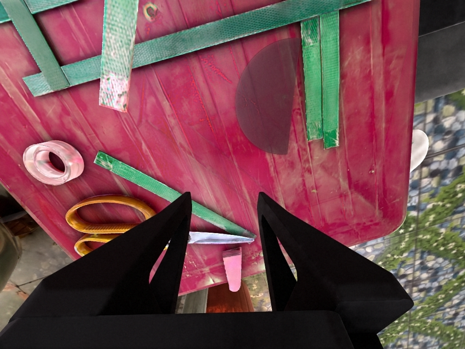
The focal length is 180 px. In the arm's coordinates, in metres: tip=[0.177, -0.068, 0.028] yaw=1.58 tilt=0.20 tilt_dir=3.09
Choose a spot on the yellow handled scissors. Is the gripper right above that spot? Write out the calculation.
Yellow handled scissors: at (71, 216)
Spot straight below the gripper: (224, 163)
Error right in the picture ≈ -0.166 m
Error up in the picture ≈ -0.058 m
Picture right, in the arm's axes = (cos(yaw), sin(yaw)) = (cos(1.58), sin(1.58)) = (-0.009, 1.000)
Picture up, in the arm's axes = (-sin(yaw), cos(yaw)) = (-1.000, -0.009)
Move = error right · picture right + error up · picture up = -0.166 · (-0.009, 1.000) + (-0.058) · (-1.000, -0.009) = (0.059, -0.165) m
New position = tip + move = (0.177, -0.068) + (0.059, -0.165) = (0.236, -0.233) m
Length of the move = √(0.059² + (-0.165)²) = 0.175 m
Lined up (within 0.02 m)? 0.175 ≥ 0.02, so no
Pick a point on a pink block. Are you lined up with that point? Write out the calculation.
Pink block: at (230, 266)
Spot straight below the gripper: (224, 163)
Error right in the picture ≈ 0.009 m
Error up in the picture ≈ -0.139 m
Picture right, in the arm's axes = (cos(yaw), sin(yaw)) = (cos(1.58), sin(1.58)) = (-0.009, 1.000)
Picture up, in the arm's axes = (-sin(yaw), cos(yaw)) = (-1.000, -0.009)
Move = error right · picture right + error up · picture up = 0.009 · (-0.009, 1.000) + (-0.139) · (-1.000, -0.009) = (0.139, 0.010) m
New position = tip + move = (0.177, -0.068) + (0.139, 0.010) = (0.316, -0.058) m
Length of the move = √(0.139² + 0.010²) = 0.139 m
Lined up (within 0.02 m)? 0.139 ≥ 0.02, so no
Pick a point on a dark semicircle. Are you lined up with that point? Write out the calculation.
Dark semicircle: at (264, 108)
Spot straight below the gripper: (224, 163)
Error right in the picture ≈ 0.038 m
Error up in the picture ≈ 0.055 m
Picture right, in the arm's axes = (cos(yaw), sin(yaw)) = (cos(1.58), sin(1.58)) = (-0.009, 1.000)
Picture up, in the arm's axes = (-sin(yaw), cos(yaw)) = (-1.000, -0.009)
Move = error right · picture right + error up · picture up = 0.038 · (-0.009, 1.000) + 0.055 · (-1.000, -0.009) = (-0.055, 0.038) m
New position = tip + move = (0.177, -0.068) + (-0.055, 0.038) = (0.122, -0.030) m
Length of the move = √((-0.055)² + 0.038²) = 0.067 m
Lined up (within 0.02 m)? 0.067 ≥ 0.02, so no
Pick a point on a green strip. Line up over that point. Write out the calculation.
Green strip: at (116, 74)
Spot straight below the gripper: (224, 163)
Error right in the picture ≈ -0.059 m
Error up in the picture ≈ 0.073 m
Picture right, in the arm's axes = (cos(yaw), sin(yaw)) = (cos(1.58), sin(1.58)) = (-0.009, 1.000)
Picture up, in the arm's axes = (-sin(yaw), cos(yaw)) = (-1.000, -0.009)
Move = error right · picture right + error up · picture up = -0.059 · (-0.009, 1.000) + 0.073 · (-1.000, -0.009) = (-0.072, -0.060) m
New position = tip + move = (0.177, -0.068) + (-0.072, -0.060) = (0.105, -0.128) m
Length of the move = √((-0.072)² + (-0.060)²) = 0.094 m
Lined up before the move (within 0.02 m)? 0.094 ≥ 0.02, so no
